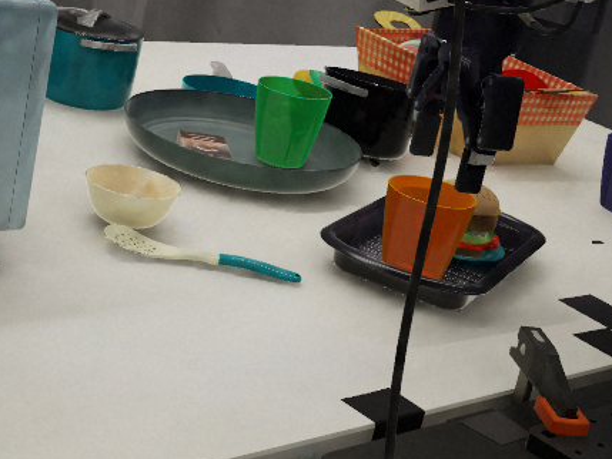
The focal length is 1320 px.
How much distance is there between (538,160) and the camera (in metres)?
1.616

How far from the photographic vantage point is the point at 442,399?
0.943 m

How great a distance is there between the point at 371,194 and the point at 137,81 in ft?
1.223

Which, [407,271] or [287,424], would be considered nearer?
[287,424]

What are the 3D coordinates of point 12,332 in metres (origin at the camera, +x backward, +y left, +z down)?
(-0.892, 0.199, 0.070)

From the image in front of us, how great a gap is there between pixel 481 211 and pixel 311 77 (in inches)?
18.34

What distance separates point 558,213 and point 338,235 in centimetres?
38.8

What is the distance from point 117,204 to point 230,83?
1.742 feet

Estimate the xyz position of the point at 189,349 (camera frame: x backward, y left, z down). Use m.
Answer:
(-0.928, 0.082, 0.085)

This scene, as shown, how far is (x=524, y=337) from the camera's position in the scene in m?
0.970

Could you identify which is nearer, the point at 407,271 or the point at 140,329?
the point at 140,329

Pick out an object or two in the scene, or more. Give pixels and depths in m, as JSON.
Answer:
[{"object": "green cup", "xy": [303, 111], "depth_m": 1.322}, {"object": "small cream bowl", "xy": [123, 187], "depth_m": 1.154}, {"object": "spatula", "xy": [123, 240], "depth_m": 1.074}]

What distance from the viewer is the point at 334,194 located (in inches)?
52.53

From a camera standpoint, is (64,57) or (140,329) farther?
(64,57)

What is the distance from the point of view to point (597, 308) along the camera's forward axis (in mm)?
1189

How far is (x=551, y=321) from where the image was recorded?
1.135m

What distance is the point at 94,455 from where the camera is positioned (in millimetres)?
770

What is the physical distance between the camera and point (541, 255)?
1296 mm
